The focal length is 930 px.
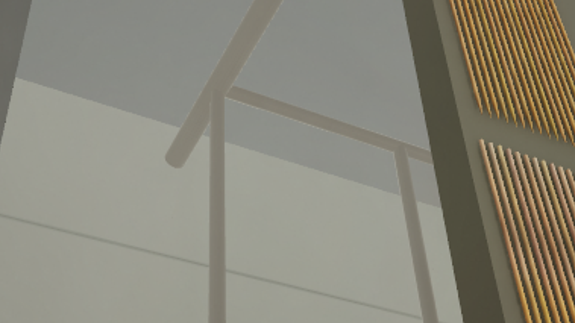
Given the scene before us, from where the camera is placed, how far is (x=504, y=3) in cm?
83.9

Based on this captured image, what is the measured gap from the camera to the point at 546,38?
2.738ft

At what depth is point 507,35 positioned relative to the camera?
80.4 cm

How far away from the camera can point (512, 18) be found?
0.825 meters

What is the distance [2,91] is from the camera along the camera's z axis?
53.9 centimetres

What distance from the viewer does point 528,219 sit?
2.099 feet

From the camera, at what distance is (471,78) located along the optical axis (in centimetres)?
72.9

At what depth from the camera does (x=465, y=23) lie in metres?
0.779

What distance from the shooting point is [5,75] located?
21.59 inches
